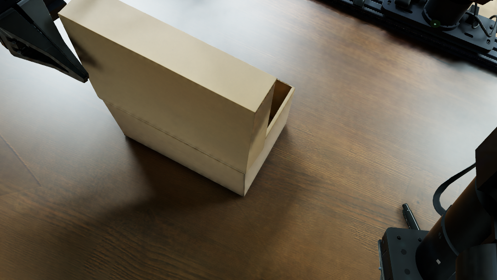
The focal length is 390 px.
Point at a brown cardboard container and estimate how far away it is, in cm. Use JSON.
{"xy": [195, 94], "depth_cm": 34.9}
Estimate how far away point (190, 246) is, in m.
0.505
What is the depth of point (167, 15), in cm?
65.0
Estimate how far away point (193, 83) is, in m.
0.335
